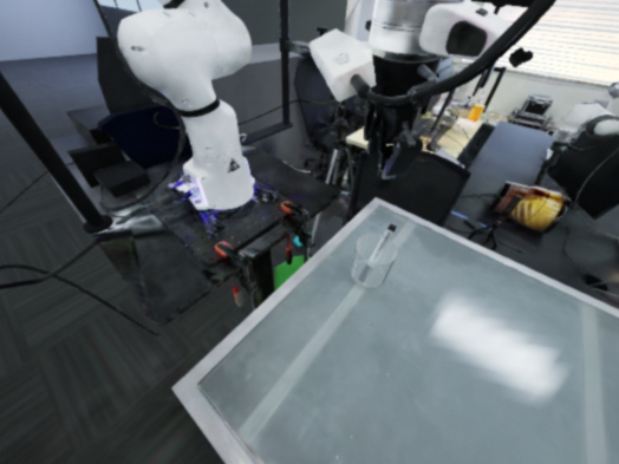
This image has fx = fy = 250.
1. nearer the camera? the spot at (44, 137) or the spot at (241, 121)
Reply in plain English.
When the spot at (44, 137) and the spot at (241, 121) are compared by distance to the camera, the closer is the spot at (44, 137).
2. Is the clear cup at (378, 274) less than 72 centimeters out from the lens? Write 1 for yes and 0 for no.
1
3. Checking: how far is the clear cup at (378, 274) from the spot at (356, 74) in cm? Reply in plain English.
The Euclidean distance from the clear cup at (378, 274) to the spot at (356, 74) measures 36.6 centimeters.
